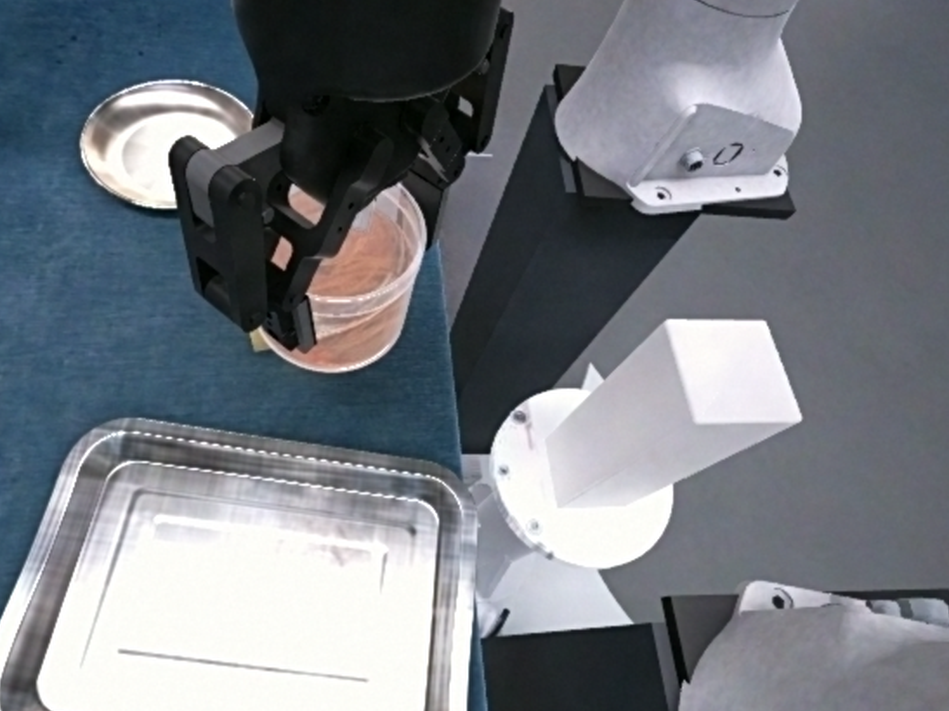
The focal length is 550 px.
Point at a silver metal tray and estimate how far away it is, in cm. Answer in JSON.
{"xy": [122, 632], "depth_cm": 30.6}
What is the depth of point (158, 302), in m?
0.393
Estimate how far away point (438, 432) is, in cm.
38.0
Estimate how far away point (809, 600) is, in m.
0.352
